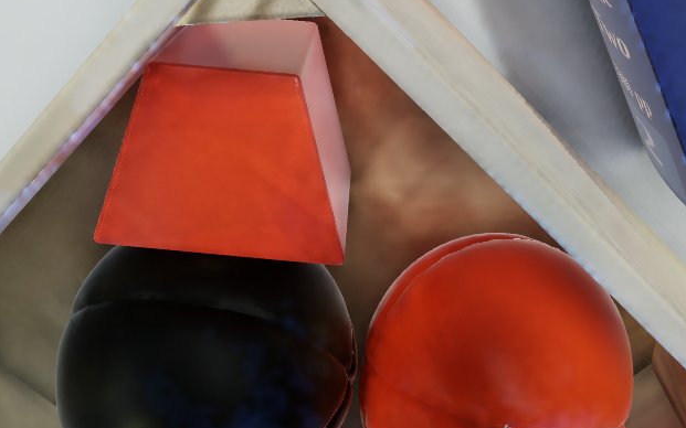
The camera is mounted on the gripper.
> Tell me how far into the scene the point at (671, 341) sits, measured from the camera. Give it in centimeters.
The point at (671, 341) sits about 11.0 cm away.
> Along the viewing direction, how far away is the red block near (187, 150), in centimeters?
12.4 cm.
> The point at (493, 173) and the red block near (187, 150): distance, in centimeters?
They're about 4.8 cm apart.
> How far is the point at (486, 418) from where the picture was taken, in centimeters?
Estimated at 13.0 cm.
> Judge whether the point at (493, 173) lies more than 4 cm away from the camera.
yep
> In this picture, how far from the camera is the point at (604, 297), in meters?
Somewhere near 0.144 m.
